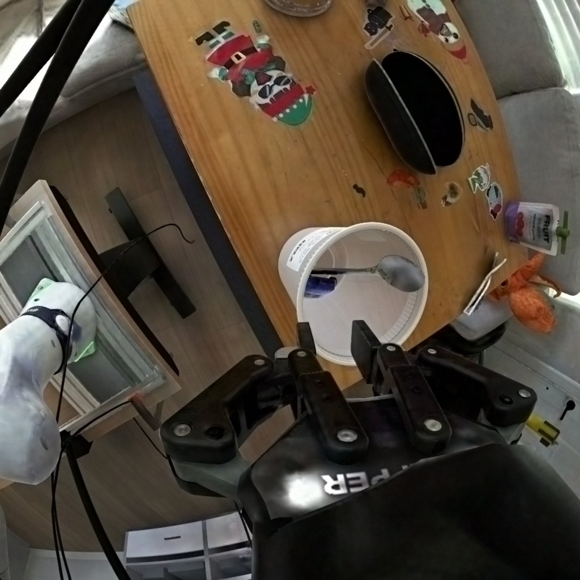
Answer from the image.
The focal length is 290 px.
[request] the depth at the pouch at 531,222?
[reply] 14.1 inches, roughly.
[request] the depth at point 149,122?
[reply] 39.2 inches, roughly.
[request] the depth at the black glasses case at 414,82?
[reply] 11.6 inches, roughly.
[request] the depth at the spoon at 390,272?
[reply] 10.2 inches, roughly.
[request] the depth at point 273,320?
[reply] 14.1 inches, roughly.
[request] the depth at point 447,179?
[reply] 14.3 inches, roughly.
